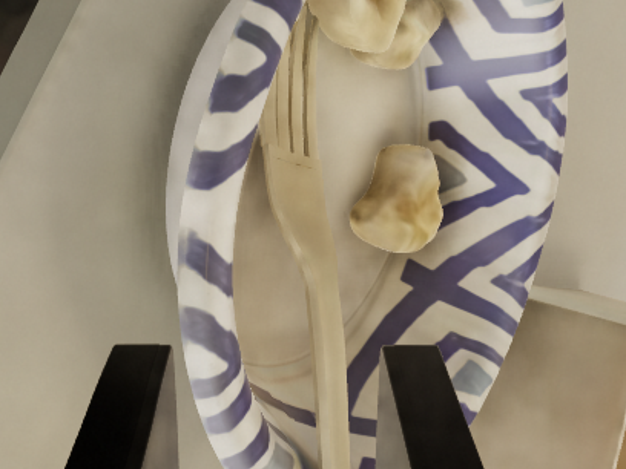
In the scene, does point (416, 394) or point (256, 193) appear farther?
point (256, 193)

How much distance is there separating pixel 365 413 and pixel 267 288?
0.133 feet

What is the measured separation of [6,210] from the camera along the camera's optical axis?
0.153 metres

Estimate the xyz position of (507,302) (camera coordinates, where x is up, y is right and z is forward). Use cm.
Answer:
(-1.9, 5.3, 25.5)

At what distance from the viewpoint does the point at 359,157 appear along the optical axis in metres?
0.238

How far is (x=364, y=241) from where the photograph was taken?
249mm

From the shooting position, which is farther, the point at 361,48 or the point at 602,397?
the point at 602,397

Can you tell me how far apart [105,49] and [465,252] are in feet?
0.428

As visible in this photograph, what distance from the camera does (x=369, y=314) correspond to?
250 mm

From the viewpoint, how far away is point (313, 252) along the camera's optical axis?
0.191 metres

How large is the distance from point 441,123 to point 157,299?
0.345ft

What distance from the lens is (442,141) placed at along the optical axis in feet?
0.842

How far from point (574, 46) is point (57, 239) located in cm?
24.5

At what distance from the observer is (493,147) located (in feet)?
0.836

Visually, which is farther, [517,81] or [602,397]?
[602,397]

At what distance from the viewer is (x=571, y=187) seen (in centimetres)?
37.7

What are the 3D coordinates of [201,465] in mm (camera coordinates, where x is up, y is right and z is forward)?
(-53, -26, 213)
